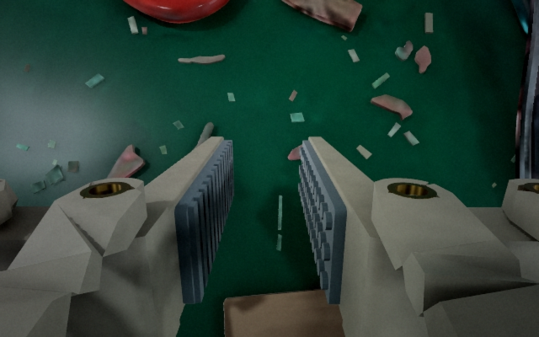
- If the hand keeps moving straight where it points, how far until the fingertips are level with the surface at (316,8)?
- Roughly 59 mm
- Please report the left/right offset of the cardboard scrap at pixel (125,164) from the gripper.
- Left by 57 mm
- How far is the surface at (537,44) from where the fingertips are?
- Roughly 122 mm
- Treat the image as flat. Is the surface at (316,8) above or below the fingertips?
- Above
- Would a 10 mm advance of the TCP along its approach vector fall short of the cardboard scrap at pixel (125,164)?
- Yes
